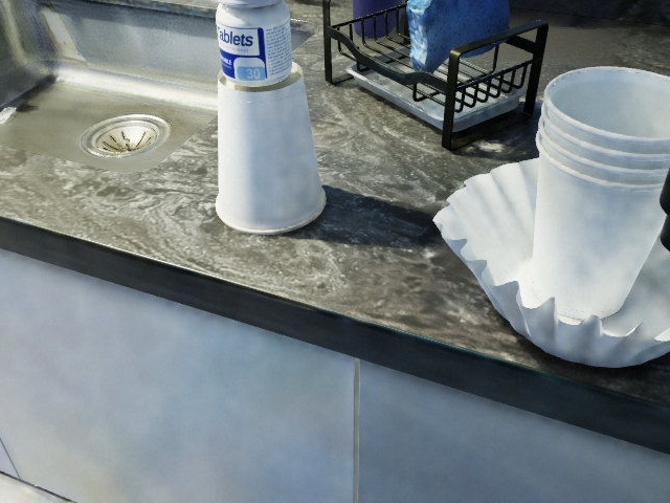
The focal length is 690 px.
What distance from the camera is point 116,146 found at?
0.980 m

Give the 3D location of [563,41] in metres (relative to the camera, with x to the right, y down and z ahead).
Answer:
(0.265, -0.243, 0.803)

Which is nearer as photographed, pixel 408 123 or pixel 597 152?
pixel 597 152

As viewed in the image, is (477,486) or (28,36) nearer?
(477,486)

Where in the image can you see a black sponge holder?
(456, 52)

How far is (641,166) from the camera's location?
355mm

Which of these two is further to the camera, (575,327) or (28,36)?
(28,36)

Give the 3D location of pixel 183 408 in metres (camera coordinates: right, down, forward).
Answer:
(-0.136, 0.141, 0.619)

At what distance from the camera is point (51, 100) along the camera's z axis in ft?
3.426

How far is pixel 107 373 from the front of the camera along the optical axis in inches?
25.15

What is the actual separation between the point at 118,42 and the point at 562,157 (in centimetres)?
82.9

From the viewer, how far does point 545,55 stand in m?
0.773

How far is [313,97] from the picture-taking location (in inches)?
27.48

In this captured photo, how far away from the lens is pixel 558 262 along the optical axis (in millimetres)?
418

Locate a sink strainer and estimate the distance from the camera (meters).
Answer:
(132, 136), 0.992 meters

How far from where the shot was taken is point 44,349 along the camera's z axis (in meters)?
0.661

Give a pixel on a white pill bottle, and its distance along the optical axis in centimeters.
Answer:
[260, 38], 44.3 centimeters

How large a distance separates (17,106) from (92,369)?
1.847ft

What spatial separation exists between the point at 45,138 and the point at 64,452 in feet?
1.415

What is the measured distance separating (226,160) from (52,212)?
0.157 meters
